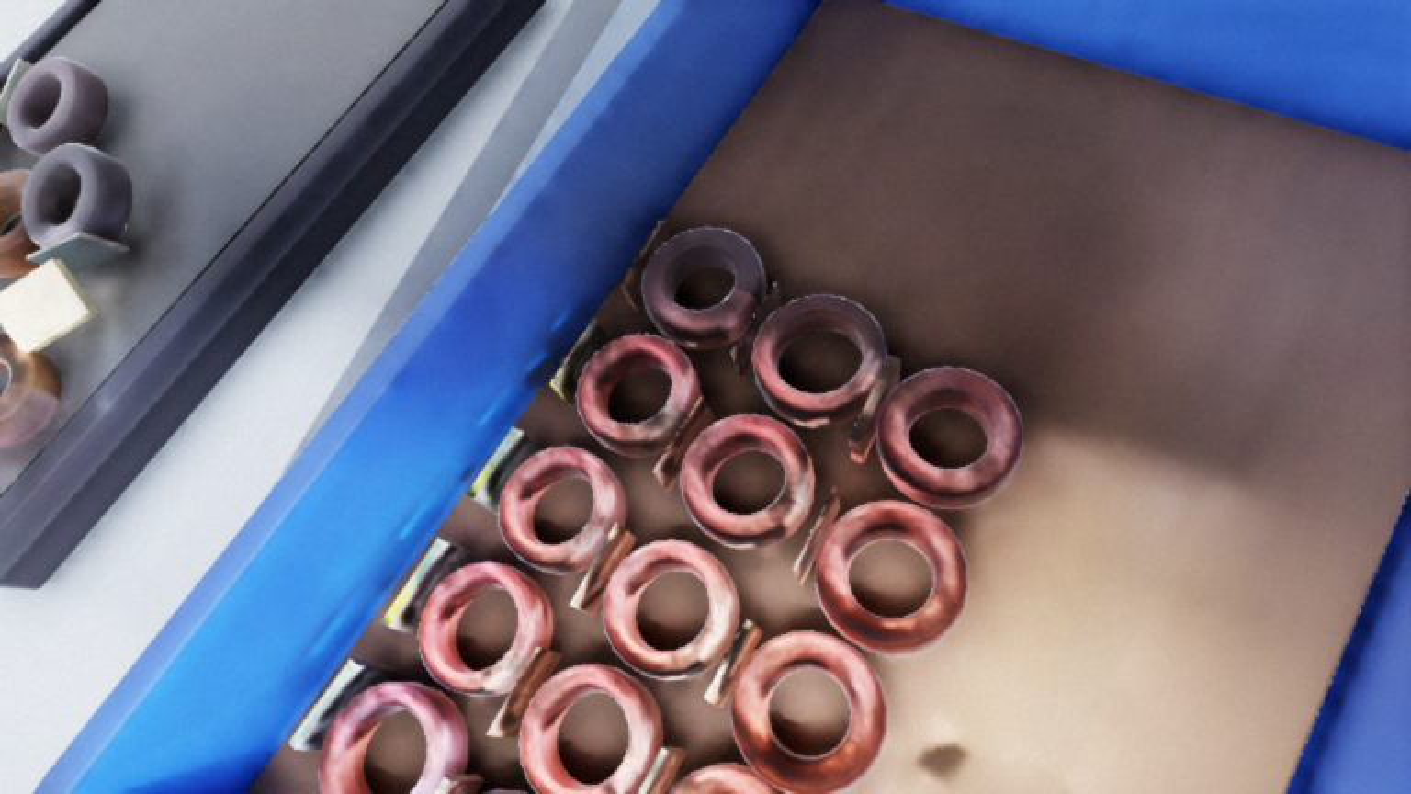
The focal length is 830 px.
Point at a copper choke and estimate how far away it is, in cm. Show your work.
Location: (647, 438)
Opposite edges: (594, 437), (660, 336)
Size in pixels = √((660 - 594)² + (437 - 336)²) = 121 px
True size ≈ 3.6 cm
Distance from the camera = focal length × true size / size in pixels = 830 × 3.6 / 121 = 24.7 cm
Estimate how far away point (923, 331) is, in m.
0.25
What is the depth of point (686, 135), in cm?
28.3
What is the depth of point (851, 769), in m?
0.19
